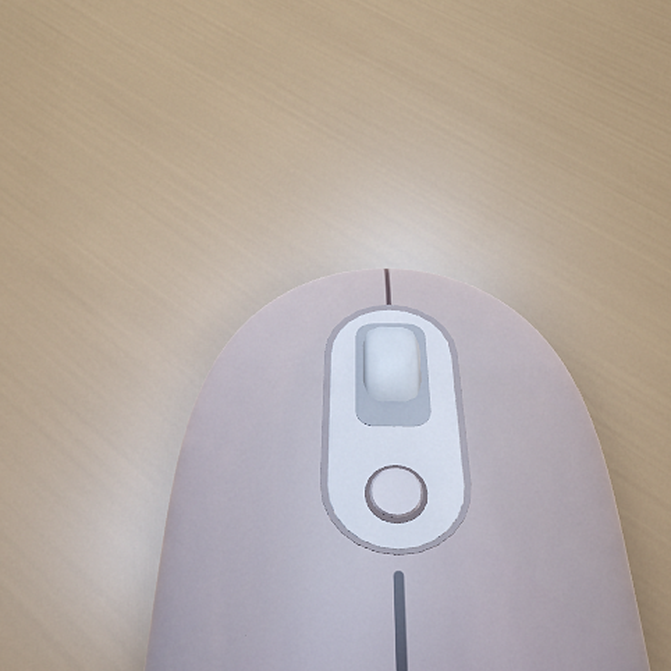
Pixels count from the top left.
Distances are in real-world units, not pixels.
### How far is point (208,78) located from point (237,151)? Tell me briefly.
~25 millimeters

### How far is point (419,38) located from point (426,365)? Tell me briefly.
~110 millimeters

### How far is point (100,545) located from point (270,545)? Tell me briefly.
~41 millimeters

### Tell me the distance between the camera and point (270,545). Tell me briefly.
Approximately 86 millimeters.

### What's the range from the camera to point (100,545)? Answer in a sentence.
The depth is 114 millimeters.

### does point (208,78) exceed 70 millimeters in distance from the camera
yes

